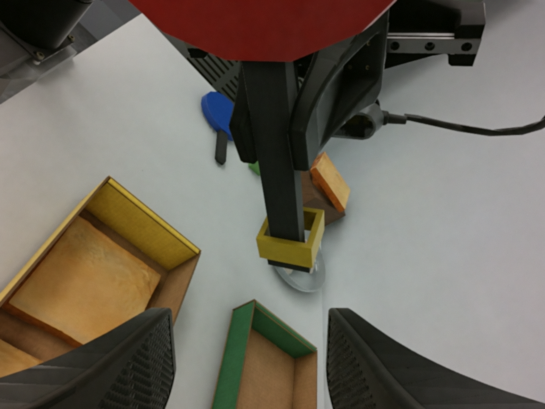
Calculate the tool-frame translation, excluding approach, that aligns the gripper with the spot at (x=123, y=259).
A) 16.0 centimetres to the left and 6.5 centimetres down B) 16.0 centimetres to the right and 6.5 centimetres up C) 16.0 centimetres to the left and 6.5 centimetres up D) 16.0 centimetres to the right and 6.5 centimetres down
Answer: A) 16.0 centimetres to the left and 6.5 centimetres down
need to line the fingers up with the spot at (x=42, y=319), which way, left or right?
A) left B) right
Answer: A) left
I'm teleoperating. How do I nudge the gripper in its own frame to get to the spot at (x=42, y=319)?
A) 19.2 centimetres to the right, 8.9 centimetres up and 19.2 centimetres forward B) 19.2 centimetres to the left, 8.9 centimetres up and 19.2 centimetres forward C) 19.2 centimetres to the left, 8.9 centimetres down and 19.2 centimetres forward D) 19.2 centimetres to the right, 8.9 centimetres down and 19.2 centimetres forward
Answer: C) 19.2 centimetres to the left, 8.9 centimetres down and 19.2 centimetres forward
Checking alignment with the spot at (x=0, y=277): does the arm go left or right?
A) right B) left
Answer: B) left
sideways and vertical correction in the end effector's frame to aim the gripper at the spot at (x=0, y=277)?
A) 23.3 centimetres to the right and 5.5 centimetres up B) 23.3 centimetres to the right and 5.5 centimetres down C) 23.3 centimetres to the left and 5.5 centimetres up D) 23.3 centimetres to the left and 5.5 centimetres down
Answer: D) 23.3 centimetres to the left and 5.5 centimetres down
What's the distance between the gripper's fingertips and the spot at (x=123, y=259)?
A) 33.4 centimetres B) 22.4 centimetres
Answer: A) 33.4 centimetres
